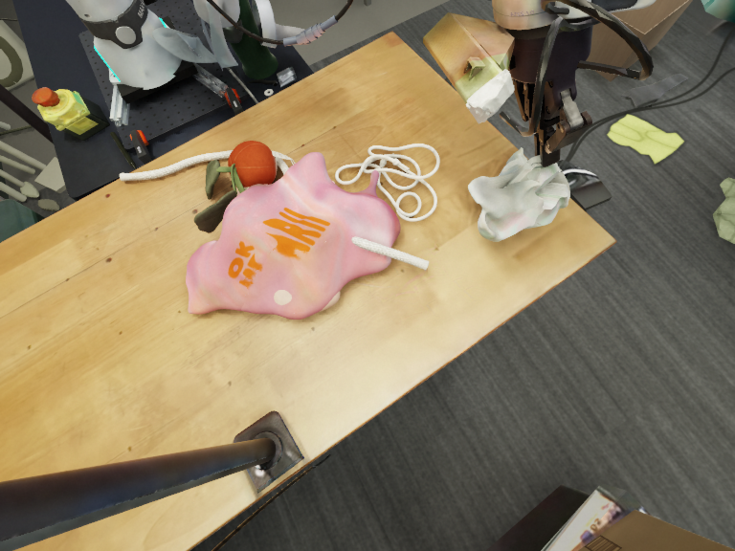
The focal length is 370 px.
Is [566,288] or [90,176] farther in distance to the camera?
[566,288]

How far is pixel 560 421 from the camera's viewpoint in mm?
1263

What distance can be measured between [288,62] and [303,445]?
2.813 ft

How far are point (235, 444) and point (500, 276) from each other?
16.24 inches

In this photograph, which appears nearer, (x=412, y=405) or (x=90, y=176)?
(x=90, y=176)

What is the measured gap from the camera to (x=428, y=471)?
1.239 metres

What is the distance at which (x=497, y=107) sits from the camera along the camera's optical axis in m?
0.300

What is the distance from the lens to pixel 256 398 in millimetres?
518

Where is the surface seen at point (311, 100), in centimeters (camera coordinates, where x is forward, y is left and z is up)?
(71.4, 10.7, 33.5)

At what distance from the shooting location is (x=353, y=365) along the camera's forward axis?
1.719ft

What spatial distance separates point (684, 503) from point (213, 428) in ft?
4.742

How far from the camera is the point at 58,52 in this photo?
0.997m

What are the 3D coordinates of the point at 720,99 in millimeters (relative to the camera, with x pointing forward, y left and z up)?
(1690, -1601, 797)

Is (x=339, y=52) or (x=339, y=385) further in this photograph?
(x=339, y=52)

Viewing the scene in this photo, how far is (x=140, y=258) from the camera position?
0.615 meters

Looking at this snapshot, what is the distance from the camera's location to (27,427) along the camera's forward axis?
20.77 inches

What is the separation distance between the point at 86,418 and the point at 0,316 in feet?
0.804
